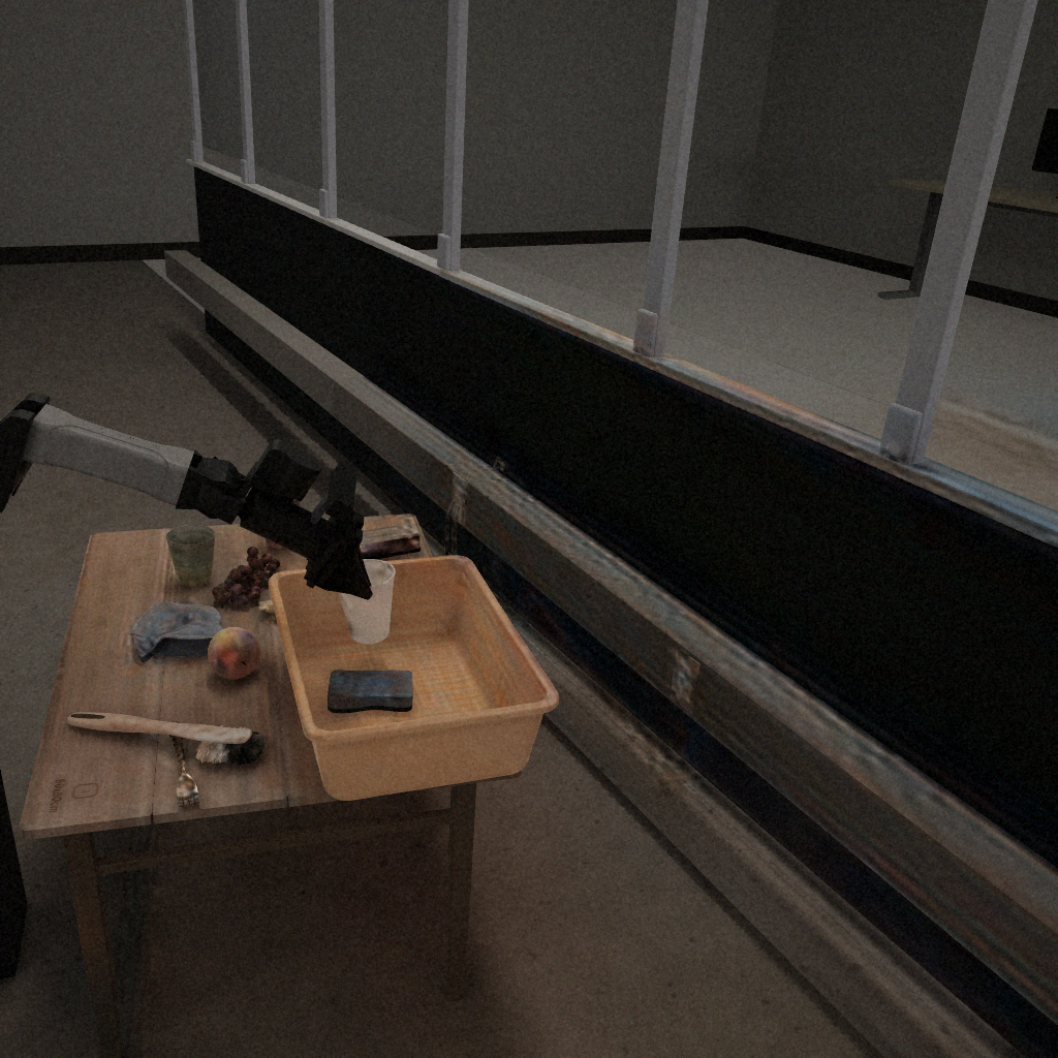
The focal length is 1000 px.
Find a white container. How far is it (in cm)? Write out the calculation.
Position in the image: (366, 615)
Edge pixels: (340, 598), (391, 603)
Size in the image = √((391 - 340)² + (603 - 598)²) = 51 px
Actual size ≈ 7.2 cm
Depth = focal length × actual size / size in the image = 1000 × 7.2 / 51 = 141.2 cm
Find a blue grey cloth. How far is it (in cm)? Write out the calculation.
Position in the image: (185, 639)
Edge pixels: (130, 634), (219, 624)
Size in the image = √((219 - 130)² + (634 - 624)²) = 90 px
Actual size ≈ 12.7 cm
Depth = focal length × actual size / size in the image = 1000 × 12.7 / 90 = 141.1 cm
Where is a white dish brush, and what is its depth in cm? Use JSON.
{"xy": [238, 751], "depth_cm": 123.5}
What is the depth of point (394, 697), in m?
1.351
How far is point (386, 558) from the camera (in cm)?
178.0
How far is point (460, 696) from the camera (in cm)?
140.3
